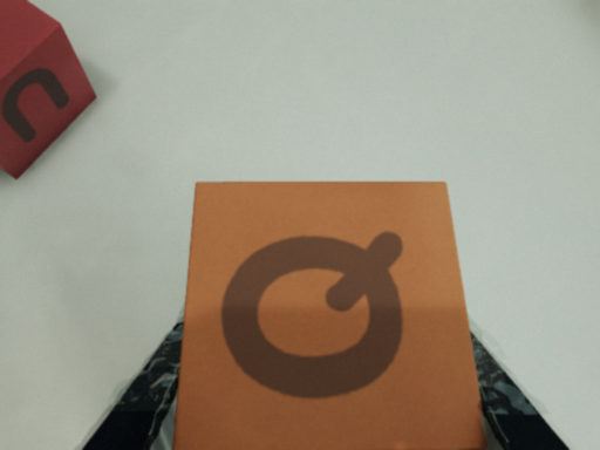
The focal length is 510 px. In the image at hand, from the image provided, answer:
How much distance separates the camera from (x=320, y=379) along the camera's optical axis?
86mm

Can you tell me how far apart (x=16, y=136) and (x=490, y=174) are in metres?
0.204

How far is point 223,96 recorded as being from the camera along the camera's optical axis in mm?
238

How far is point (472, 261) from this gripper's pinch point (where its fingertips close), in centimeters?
13.7

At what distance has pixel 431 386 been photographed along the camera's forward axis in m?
0.085

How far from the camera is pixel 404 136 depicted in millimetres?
243

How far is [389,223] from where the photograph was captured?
0.098 meters

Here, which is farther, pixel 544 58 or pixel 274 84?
pixel 544 58

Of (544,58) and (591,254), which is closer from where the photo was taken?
(591,254)

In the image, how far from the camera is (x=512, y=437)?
0.258 ft

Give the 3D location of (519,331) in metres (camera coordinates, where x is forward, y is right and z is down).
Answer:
(0.221, 0.094, 0.046)

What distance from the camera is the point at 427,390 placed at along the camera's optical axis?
85 mm

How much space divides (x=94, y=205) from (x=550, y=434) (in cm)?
18.9

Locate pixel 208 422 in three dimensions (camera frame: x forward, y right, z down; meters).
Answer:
(0.083, -0.015, 0.032)

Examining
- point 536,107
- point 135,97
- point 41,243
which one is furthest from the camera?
point 536,107

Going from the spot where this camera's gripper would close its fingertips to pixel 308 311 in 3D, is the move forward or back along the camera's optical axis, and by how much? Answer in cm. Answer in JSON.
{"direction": "back", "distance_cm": 2.0}

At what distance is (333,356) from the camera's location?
87 mm

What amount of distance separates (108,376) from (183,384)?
128mm

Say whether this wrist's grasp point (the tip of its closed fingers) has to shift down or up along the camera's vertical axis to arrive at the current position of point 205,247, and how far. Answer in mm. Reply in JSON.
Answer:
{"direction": "up", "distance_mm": 17}

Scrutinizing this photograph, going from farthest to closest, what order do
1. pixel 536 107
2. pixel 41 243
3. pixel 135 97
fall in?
pixel 536 107 > pixel 135 97 > pixel 41 243

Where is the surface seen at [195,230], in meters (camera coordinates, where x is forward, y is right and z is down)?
(0.097, -0.020, 0.001)

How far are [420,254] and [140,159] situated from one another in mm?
161

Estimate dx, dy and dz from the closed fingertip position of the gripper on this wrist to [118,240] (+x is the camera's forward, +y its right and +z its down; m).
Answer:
(0.101, -0.079, -0.015)

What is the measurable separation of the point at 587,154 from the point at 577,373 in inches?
4.16

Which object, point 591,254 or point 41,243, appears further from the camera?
point 591,254

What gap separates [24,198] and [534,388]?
22.6cm

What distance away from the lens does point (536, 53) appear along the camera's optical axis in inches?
10.48
